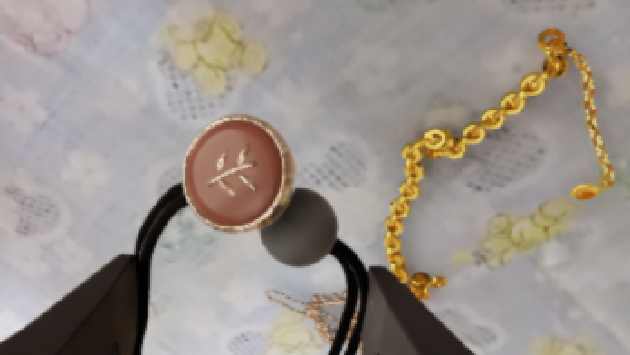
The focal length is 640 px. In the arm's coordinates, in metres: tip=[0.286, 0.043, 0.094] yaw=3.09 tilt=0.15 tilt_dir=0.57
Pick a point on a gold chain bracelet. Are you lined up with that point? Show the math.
Gold chain bracelet: pixel (515, 104)
Going straight down, the gripper lands at: (294, 90)
Error right in the image ~ 0.057 m
Error up in the image ~ 0.005 m (measured in the arm's xy plane; from this camera angle, the point appears below the landing spot)
Image right, in the arm's axes = (cos(yaw), sin(yaw)) = (cos(3.09), sin(3.09)) = (-0.999, 0.052)
Image up, in the arm's axes = (-sin(yaw), cos(yaw)) = (-0.052, -0.999)
Move = error right * image right + error up * image up = 0.057 * (-0.999, 0.052) + 0.005 * (-0.052, -0.999) = (-0.057, -0.002) m
Goal = tip + move = (0.286, 0.043) + (-0.057, -0.002) = (0.229, 0.041) m
Length of the move = sqrt((-0.057)**2 + (-0.002)**2) = 0.057 m
Lined up (within 0.02 m)? 0.057 >= 0.02, so no
